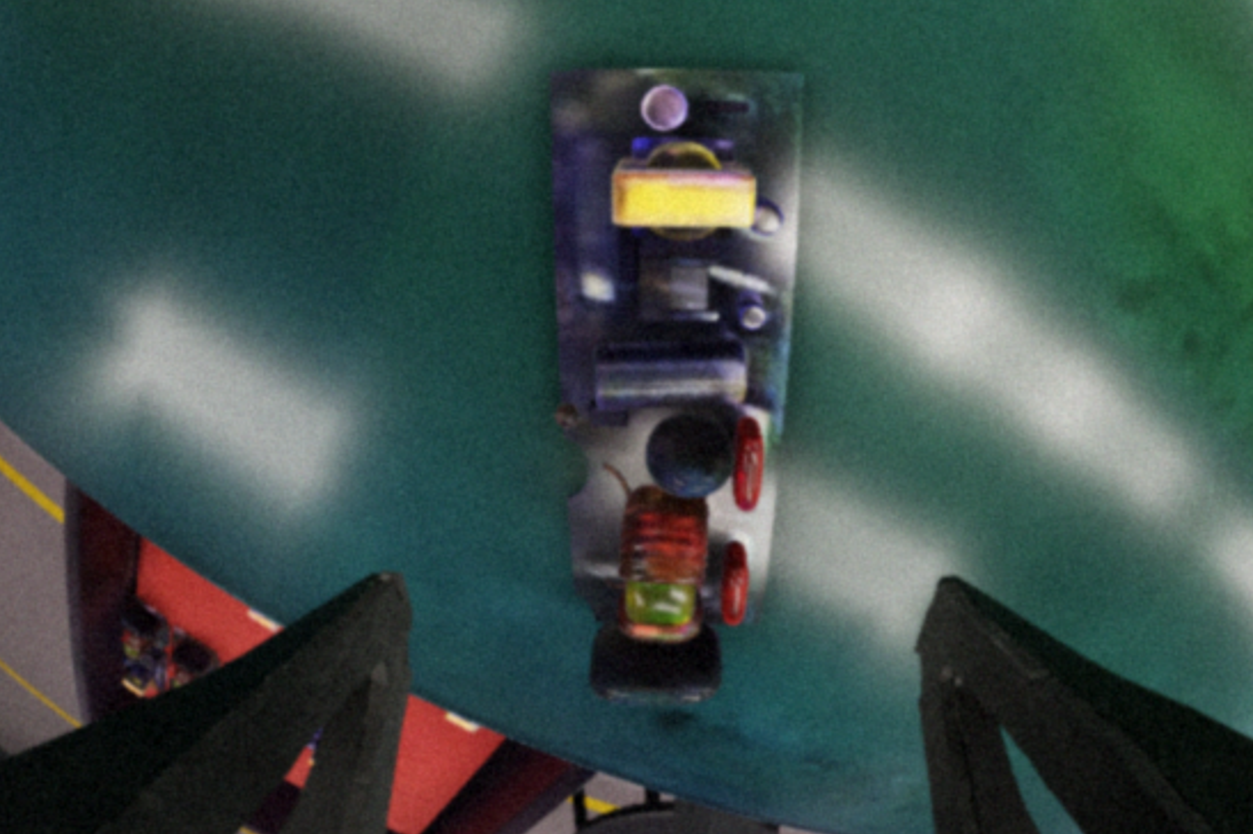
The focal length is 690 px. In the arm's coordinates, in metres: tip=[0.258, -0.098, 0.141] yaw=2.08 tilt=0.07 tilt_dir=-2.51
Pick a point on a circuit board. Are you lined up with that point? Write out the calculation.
Circuit board: pixel (633, 308)
Going straight down, the gripper lands at: (669, 390)
Gap right in the picture: about -0.010 m
Gap up in the picture: about 0.016 m
Picture right, in the arm's axes = (cos(yaw), sin(yaw)) = (cos(2.08), sin(2.08)) = (-0.487, 0.873)
Picture up, in the arm's axes = (-sin(yaw), cos(yaw)) = (-0.873, -0.487)
Move = gap right * picture right + gap up * picture up = -0.010 * (-0.487, 0.873) + 0.016 * (-0.873, -0.487) = (-0.009, -0.017) m
New position = tip + move = (0.258, -0.098) + (-0.009, -0.017) = (0.249, -0.115) m
Length of the move = sqrt((-0.009)^2 + (-0.017)^2) = 0.019 m
Lined up (within 0.02 m)? 0.019 < 0.02, so yes
